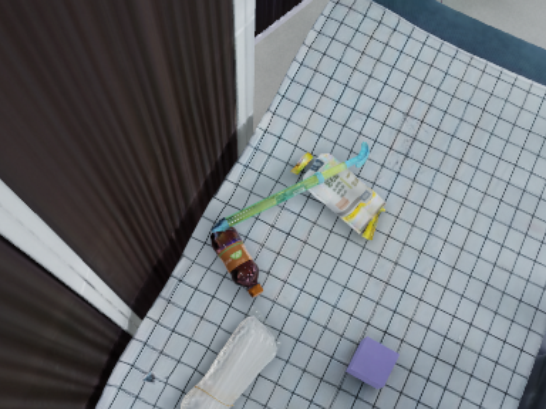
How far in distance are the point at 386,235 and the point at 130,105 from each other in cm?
68.0

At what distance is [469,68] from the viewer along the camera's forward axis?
151.2 centimetres

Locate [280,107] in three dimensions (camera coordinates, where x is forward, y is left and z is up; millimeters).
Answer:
(1466, -17, 215)

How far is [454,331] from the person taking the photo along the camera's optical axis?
1321 mm

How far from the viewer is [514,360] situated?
1.307m

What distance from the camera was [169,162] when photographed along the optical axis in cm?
116.3

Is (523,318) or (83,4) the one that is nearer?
(83,4)

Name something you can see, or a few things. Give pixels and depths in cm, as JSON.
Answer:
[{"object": "purple cube", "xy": [370, 367], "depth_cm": 122.8}, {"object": "brown soda bottle", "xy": [241, 259], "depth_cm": 129.8}]

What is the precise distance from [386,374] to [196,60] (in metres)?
0.658

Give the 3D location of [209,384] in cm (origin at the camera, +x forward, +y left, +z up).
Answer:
(122.5, 11.6, -33.0)

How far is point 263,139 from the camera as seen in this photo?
1.440 meters

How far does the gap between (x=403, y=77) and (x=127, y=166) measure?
0.761m

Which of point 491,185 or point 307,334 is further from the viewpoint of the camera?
point 491,185

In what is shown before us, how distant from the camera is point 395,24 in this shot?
154.2cm

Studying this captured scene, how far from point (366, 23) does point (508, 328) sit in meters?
0.753

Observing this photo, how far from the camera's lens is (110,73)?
0.784m

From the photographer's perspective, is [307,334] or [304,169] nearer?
[307,334]

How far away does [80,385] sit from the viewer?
120.1cm
